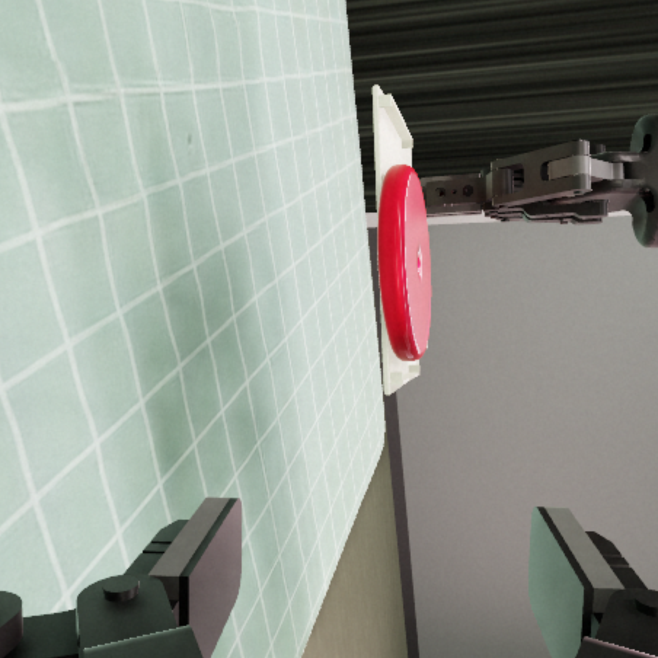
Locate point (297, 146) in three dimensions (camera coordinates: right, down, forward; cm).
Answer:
(-2.5, -15.3, 56.2)

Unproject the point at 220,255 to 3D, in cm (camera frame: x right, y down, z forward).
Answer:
(-6.6, -4.7, 42.8)

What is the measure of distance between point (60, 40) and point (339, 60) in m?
0.441

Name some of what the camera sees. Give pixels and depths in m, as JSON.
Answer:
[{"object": "red round disc", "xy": [405, 246], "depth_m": 0.294}]

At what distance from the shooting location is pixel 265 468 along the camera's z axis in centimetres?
49.2

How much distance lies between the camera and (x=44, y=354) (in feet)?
0.915

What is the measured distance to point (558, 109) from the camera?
132.8 centimetres

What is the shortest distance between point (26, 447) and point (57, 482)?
0.024 meters

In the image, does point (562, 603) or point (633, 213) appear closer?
point (562, 603)

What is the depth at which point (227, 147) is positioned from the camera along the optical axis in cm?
44.0

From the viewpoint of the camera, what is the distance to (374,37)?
4.277 feet

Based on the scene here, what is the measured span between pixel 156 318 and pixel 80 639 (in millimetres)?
275

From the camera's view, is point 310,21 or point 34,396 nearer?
point 34,396

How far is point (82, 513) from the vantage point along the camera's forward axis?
0.302 meters

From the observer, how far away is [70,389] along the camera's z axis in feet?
0.963

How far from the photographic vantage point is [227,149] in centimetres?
44.0

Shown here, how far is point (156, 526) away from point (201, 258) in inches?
5.92
